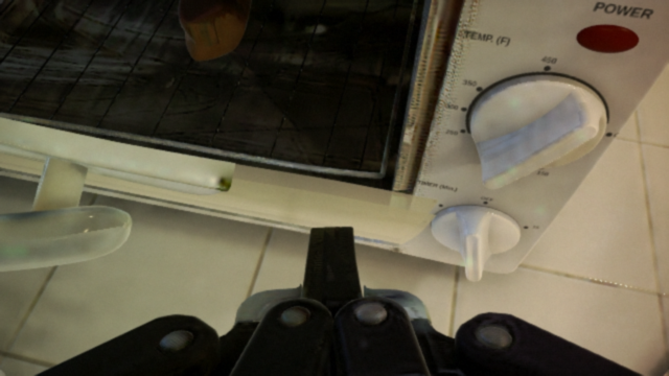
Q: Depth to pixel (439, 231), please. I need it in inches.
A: ~9.1 inches.
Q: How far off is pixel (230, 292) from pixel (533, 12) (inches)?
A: ~8.2 inches.
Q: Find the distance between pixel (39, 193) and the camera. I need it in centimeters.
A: ~10.8 centimeters.
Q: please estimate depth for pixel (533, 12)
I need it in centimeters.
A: ~13.9 centimeters.
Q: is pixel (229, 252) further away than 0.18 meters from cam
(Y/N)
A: Y.
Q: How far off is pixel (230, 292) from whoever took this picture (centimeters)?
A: ~28.0 centimeters.
